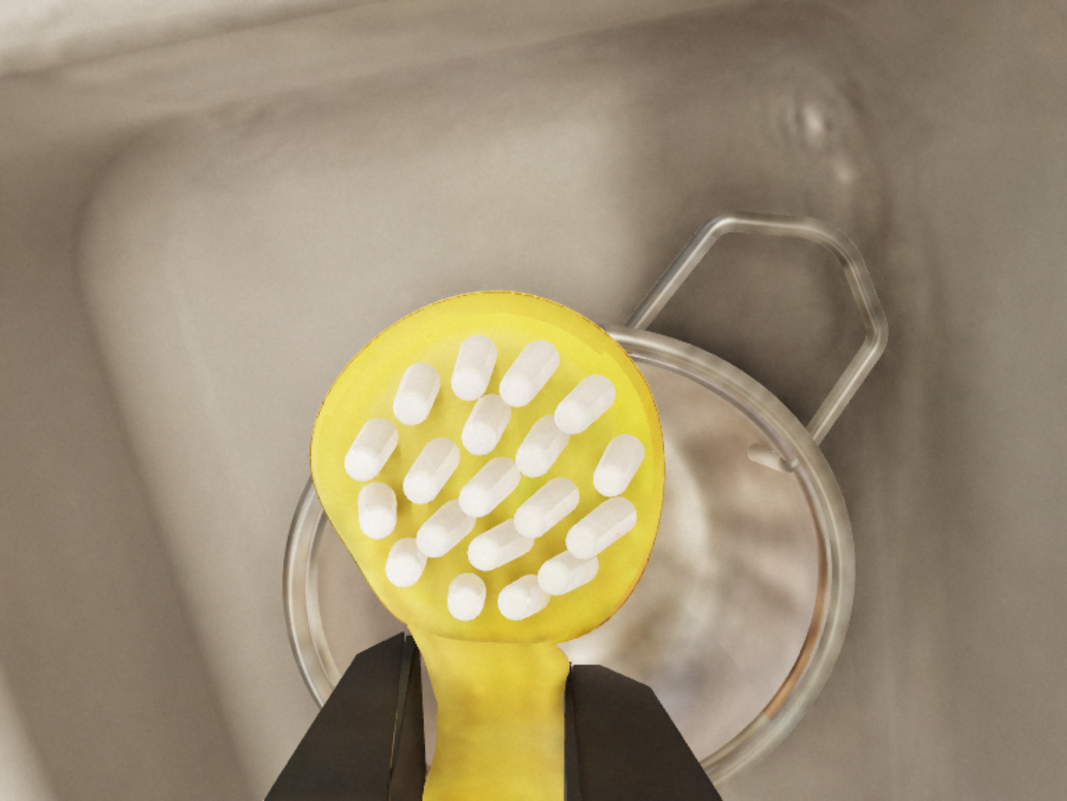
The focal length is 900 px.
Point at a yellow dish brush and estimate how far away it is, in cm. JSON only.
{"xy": [425, 477], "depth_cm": 9.2}
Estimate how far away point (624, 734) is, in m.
0.102
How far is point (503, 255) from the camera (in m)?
0.167
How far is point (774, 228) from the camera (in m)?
0.136
